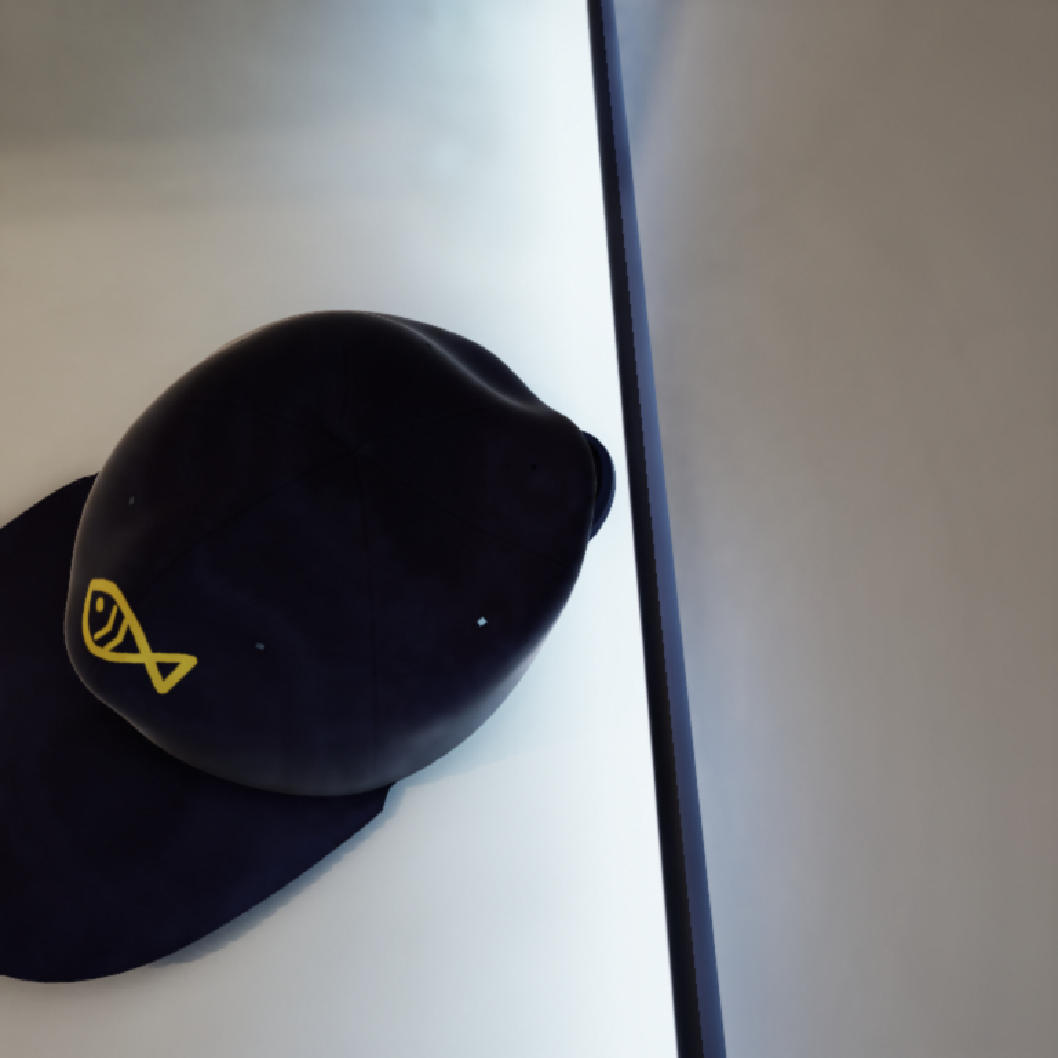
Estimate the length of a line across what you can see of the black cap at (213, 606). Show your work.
Real size: about 14.6 cm
Opposite edges: (99, 471), (383, 805)
Size in pixels = sqrt((383 - 99)^2 + (805 - 471)^2) = 438 px
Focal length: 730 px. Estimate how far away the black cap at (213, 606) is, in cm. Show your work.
Distance = focal length * real size / size in pixels = 730 * 14.6 / 438 = 24.3 cm
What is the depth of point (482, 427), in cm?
24.6
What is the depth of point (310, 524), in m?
0.20
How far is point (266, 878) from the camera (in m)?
0.24
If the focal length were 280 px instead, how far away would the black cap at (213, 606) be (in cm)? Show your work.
Distance = focal length * real size / size in pixels = 280 * 14.6 / 438 = 9.3 cm
